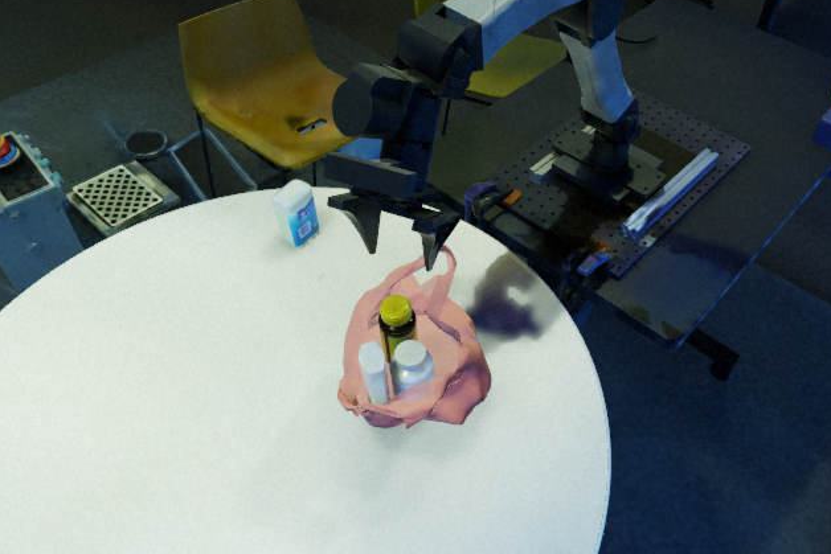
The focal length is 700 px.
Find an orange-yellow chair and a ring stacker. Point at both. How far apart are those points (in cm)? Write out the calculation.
Orange-yellow chair: at (249, 48), depth ~ 193.4 cm
Ring stacker: at (7, 158), depth ~ 221.1 cm
Offset in the image plane ~ 90.1 cm
Depth offset = 221.1 - 193.4 = 27.7 cm
Total distance = sqrt(offset in the image plane**2 + depth offset**2) = sqrt(90.1**2 + 27.7**2) = 94.3 cm
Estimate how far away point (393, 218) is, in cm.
116.4
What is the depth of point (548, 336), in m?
1.010
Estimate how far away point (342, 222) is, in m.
1.156
